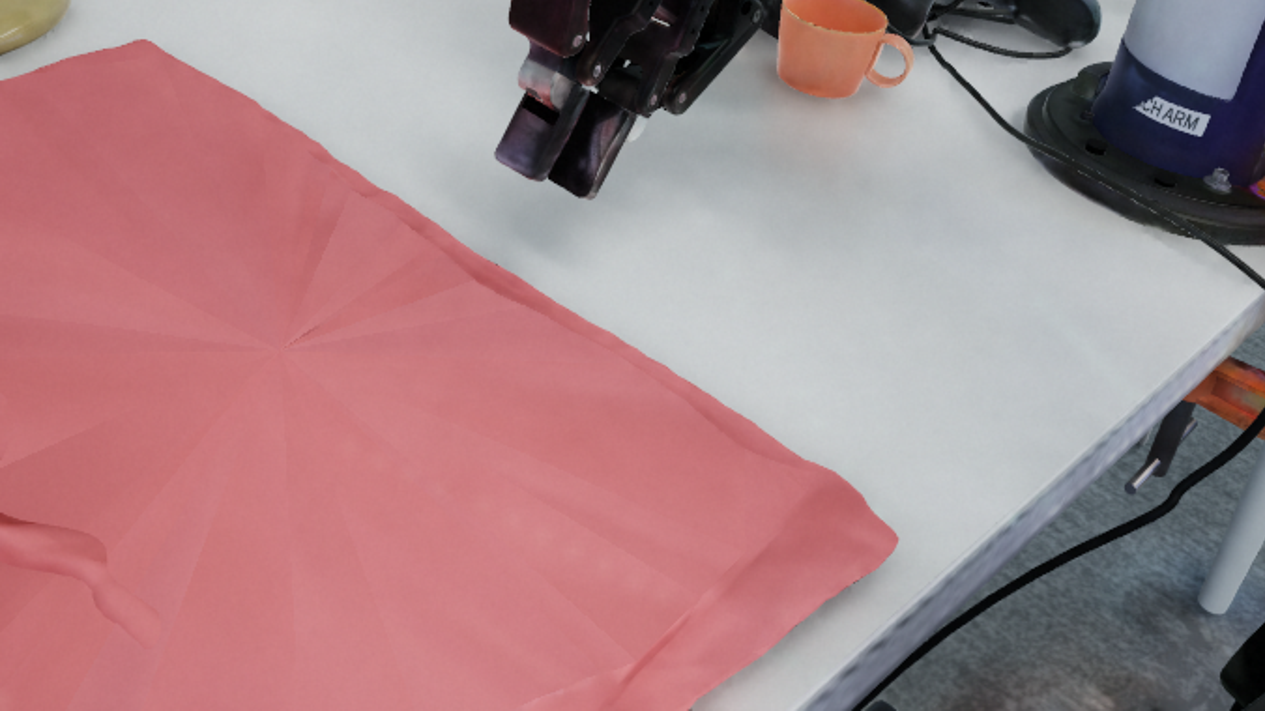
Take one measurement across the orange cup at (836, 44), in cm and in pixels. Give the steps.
Physical size ≈ 7.0 cm
Edge pixels: (778, 41), (910, 48)
Size in the image = sqrt((910 - 778)^2 + (48 - 41)^2) = 132 px
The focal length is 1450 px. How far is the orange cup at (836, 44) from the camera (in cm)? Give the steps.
Distance from the camera = focal length * physical size / size in the image = 1450 * 7.0 / 132 = 76.9 cm
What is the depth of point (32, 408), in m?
0.437
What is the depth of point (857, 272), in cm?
62.4
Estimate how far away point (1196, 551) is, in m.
1.675
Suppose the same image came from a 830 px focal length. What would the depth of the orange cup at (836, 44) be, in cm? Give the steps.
Distance from the camera = focal length * physical size / size in the image = 830 * 7.0 / 132 = 44.0 cm
